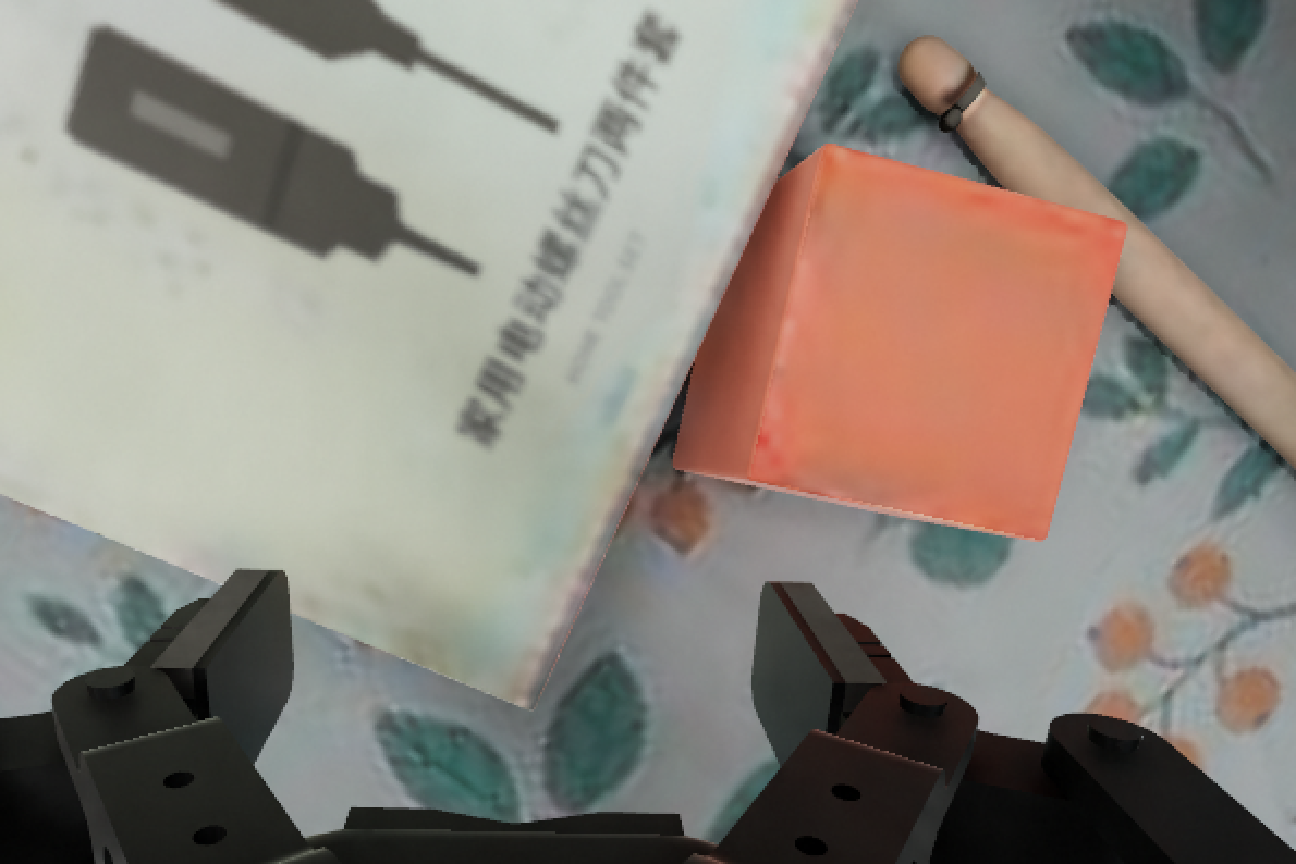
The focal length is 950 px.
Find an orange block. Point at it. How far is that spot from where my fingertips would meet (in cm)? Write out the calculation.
Where the fingertips would meet: pixel (524, 626), depth ≈ 15.4 cm
Orange block: pixel (863, 270), depth ≈ 19.1 cm
Forward = object depth − fingertip depth = 19.1 − 15.4 = 3.7 cm
Right of the fingertips ≈ 6.7 cm
Down from the fingertips ≈ -6.9 cm
Straight-line distance = √(forward² + right² + down²) = √(3.7² + 6.7² + (-6.9)²) = 10.3 cm
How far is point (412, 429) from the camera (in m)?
0.203
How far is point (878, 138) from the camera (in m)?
0.258
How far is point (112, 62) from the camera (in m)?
0.188
